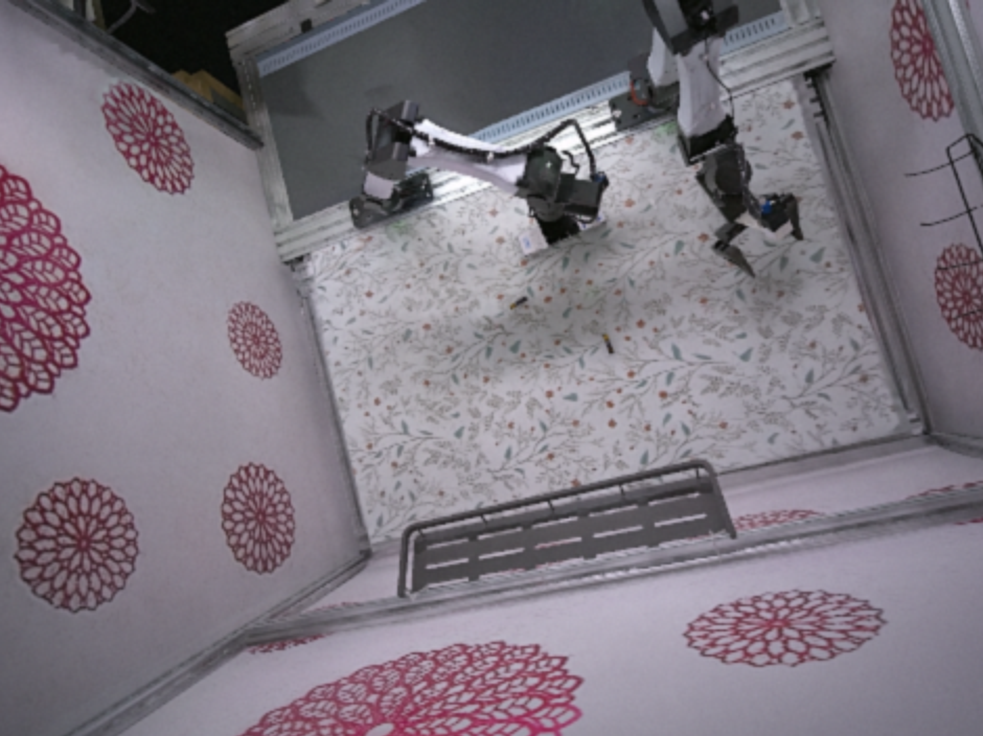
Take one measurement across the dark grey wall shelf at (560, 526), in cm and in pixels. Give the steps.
Physical size: about 9.9 cm
Edges: (554, 491), (566, 560)
Size in the image = sqrt((566 - 554)^2 + (560 - 491)^2) = 70 px
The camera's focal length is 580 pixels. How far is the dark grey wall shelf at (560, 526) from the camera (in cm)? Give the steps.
Distance from the camera = focal length * physical size / size in the image = 580 * 9.9 / 70 = 82.0 cm
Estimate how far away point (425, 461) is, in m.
1.31
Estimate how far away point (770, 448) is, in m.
1.12
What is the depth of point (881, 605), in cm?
52.5
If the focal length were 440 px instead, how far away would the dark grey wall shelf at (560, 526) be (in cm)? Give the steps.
Distance from the camera = focal length * physical size / size in the image = 440 * 9.9 / 70 = 62.2 cm
